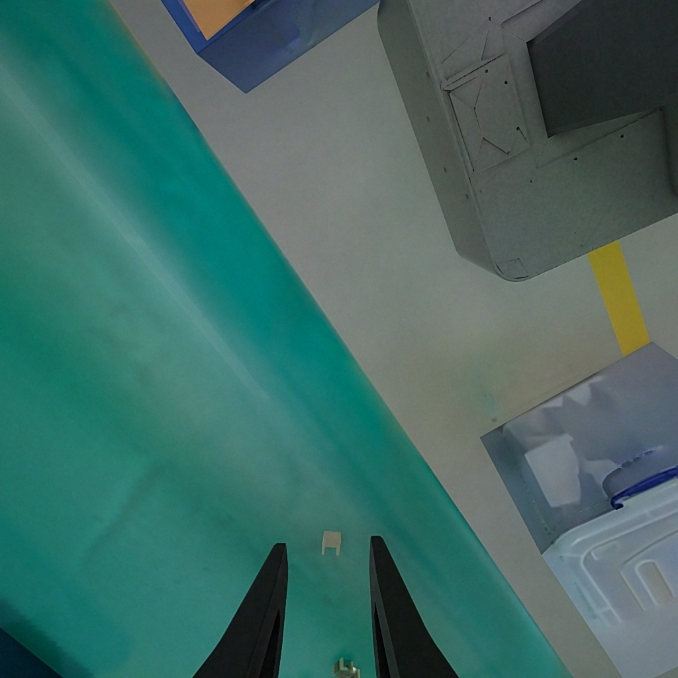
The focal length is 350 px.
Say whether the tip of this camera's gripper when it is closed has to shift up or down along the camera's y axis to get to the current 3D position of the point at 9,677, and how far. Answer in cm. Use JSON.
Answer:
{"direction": "down", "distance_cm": 6.2}

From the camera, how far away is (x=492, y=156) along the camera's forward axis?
507mm

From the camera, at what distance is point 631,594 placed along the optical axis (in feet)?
2.36

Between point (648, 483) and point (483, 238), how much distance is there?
0.51 meters

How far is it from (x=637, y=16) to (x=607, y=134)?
8.75 inches

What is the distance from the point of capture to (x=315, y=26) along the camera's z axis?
1.885 feet

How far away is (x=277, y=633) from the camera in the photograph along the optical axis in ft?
0.29

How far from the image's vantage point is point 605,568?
0.69 m

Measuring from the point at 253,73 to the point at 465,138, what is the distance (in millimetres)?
390

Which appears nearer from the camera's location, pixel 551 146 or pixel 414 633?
pixel 414 633

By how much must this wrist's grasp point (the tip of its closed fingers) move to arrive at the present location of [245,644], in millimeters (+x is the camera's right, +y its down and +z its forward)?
(-15, -4, -36)

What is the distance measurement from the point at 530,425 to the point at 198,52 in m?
1.02

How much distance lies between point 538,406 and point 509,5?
861 mm

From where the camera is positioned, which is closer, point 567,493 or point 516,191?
point 516,191

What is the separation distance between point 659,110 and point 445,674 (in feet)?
2.33

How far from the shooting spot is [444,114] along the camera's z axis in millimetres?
486

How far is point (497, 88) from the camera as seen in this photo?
0.47 metres

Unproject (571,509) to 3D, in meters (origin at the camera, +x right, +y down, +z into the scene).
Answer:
(0.469, 0.344, 0.705)

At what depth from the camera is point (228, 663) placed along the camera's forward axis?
0.07m

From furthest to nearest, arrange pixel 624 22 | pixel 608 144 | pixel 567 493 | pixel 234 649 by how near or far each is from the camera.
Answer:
pixel 567 493 → pixel 608 144 → pixel 624 22 → pixel 234 649

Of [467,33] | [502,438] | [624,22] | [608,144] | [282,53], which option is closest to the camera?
[624,22]

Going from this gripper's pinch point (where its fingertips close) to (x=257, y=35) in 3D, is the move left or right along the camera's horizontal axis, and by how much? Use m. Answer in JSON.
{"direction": "left", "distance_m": 0.112}

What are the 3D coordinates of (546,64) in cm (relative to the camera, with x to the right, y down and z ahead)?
(26.1, -34.5, 44.0)

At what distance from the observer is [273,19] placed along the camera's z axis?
481 mm

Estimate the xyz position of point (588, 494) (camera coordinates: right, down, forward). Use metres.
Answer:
(0.502, 0.314, 0.704)

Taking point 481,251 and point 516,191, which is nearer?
point 516,191

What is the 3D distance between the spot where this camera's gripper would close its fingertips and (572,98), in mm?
556
